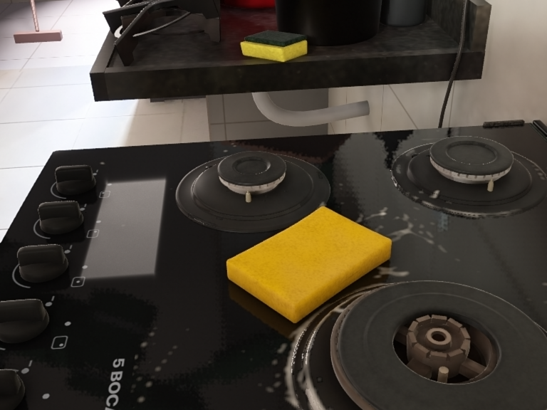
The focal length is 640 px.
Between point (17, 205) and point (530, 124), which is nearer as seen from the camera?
point (530, 124)

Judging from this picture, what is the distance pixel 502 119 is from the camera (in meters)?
0.902

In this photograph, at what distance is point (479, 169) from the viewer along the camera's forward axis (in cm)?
62.7

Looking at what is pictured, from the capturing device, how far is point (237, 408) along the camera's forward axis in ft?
1.376

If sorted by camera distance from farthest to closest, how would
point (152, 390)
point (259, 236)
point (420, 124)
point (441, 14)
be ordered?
1. point (420, 124)
2. point (441, 14)
3. point (259, 236)
4. point (152, 390)

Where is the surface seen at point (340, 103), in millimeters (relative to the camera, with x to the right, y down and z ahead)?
(233, -355, 2237)

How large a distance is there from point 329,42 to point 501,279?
577 mm

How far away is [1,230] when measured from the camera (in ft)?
7.360

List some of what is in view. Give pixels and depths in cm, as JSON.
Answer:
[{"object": "yellow sponge", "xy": [318, 261], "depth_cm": 52.2}, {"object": "burner knob", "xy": [66, 179], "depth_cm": 66.8}, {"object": "black burner cap", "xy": [476, 155], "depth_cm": 65.7}]

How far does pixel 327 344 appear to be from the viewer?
0.453 metres

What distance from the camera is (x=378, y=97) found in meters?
1.649

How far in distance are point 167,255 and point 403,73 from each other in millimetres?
538

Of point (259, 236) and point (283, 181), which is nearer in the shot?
point (259, 236)

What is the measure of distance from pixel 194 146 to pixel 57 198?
0.171 metres

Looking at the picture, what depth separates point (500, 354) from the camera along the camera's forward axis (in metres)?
0.408

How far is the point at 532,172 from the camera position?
2.199ft

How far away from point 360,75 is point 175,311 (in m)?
0.563

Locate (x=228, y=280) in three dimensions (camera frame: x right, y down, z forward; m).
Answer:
(-0.037, 0.063, 0.534)
